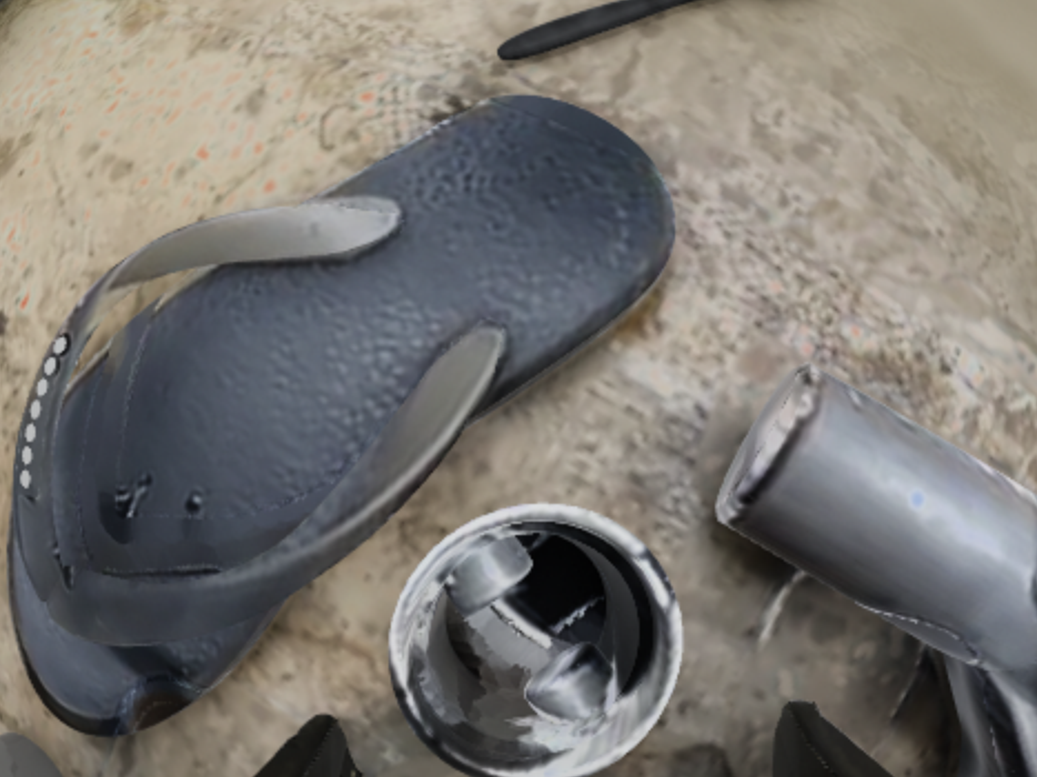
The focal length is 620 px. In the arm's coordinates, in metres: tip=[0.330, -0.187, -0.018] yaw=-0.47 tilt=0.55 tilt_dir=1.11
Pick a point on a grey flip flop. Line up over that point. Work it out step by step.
Grey flip flop: at (278, 471)
Going straight down, the gripper lands at: (560, 682)
Gap right in the image ~ -0.079 m
Gap up in the image ~ 0.046 m
Image right, in the arm's axes = (cos(yaw), sin(yaw)) = (cos(-0.47), sin(-0.47)) = (0.892, -0.453)
Image up, in the arm's axes = (-sin(yaw), cos(yaw)) = (0.453, 0.892)
Move = gap right * image right + gap up * image up = -0.079 * (0.892, -0.453) + 0.046 * (0.453, 0.892) = (-0.050, 0.077) m
Target = tip + move = (0.330, -0.187) + (-0.050, 0.077) = (0.280, -0.110) m
Length of the move = sqrt((-0.050)**2 + 0.077**2) = 0.092 m
Lined up before the move (within 0.02 m)? 0.092 >= 0.02, so no
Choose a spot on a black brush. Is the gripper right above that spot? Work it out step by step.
Black brush: at (580, 25)
Going straight down, the gripper lands at: (560, 682)
Gap right in the image ~ 0.011 m
Gap up in the image ~ 0.199 m
Image right, in the arm's axes = (cos(yaw), sin(yaw)) = (cos(-0.47), sin(-0.47)) = (0.892, -0.453)
Image up, in the arm's axes = (-sin(yaw), cos(yaw)) = (0.453, 0.892)
Move = gap right * image right + gap up * image up = 0.011 * (0.892, -0.453) + 0.199 * (0.453, 0.892) = (0.100, 0.173) m
Target = tip + move = (0.330, -0.187) + (0.100, 0.173) = (0.430, -0.014) m
Length of the move = sqrt(0.100**2 + 0.173**2) = 0.200 m
Lined up (within 0.02 m)? 0.200 >= 0.02, so no
